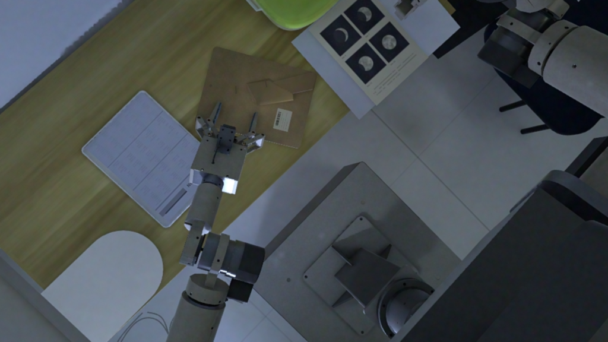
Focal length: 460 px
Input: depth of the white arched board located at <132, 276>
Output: approx. 86.8 cm
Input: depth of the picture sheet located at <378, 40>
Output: approx. 94.2 cm
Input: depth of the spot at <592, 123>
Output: approx. 132.7 cm
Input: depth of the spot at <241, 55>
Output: approx. 90.9 cm
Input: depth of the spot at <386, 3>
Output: approx. 95.0 cm
